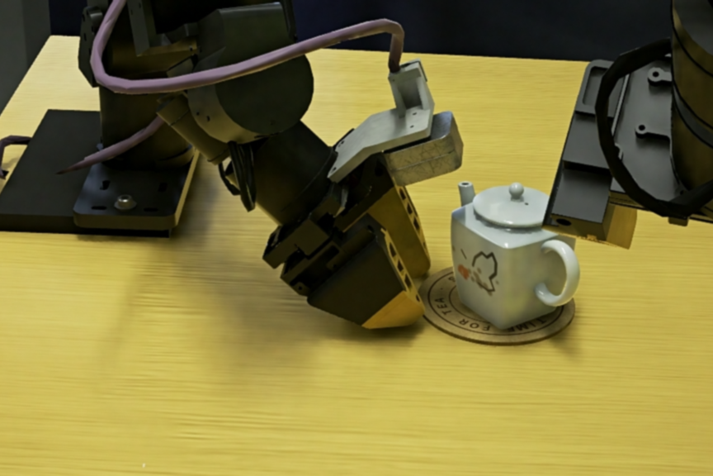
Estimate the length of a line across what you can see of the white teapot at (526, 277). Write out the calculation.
True size ≈ 8.5 cm
Opposite edges: (450, 237), (569, 300)
Size in pixels = √((569 − 450)² + (300 − 237)²) = 135 px
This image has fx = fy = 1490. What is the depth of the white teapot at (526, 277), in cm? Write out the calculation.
Distance from the camera = focal length × true size ÷ size in pixels = 1490 × 8.5 ÷ 135 = 93.8 cm
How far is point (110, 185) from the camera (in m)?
1.04
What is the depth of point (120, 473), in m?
0.78
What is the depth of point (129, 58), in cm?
99.3
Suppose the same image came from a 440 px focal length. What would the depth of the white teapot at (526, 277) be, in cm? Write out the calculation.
Distance from the camera = focal length × true size ÷ size in pixels = 440 × 8.5 ÷ 135 = 27.7 cm
